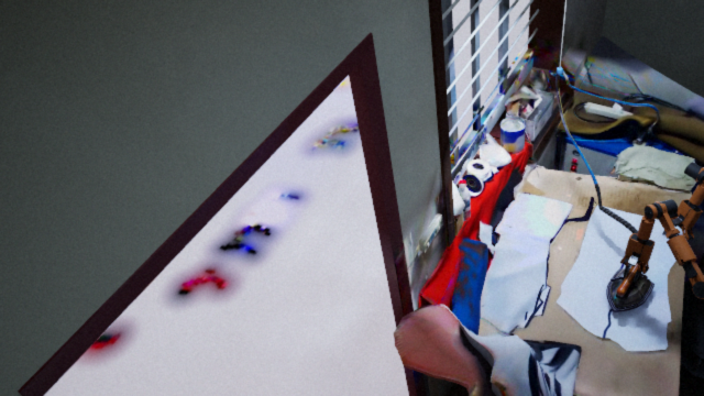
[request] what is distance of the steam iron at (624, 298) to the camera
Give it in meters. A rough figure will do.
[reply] Maybe 2.4 meters.
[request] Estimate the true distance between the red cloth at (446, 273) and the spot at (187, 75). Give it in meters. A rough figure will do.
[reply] I get 1.7 meters.
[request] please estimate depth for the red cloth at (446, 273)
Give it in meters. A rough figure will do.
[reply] Somewhere near 2.6 meters.
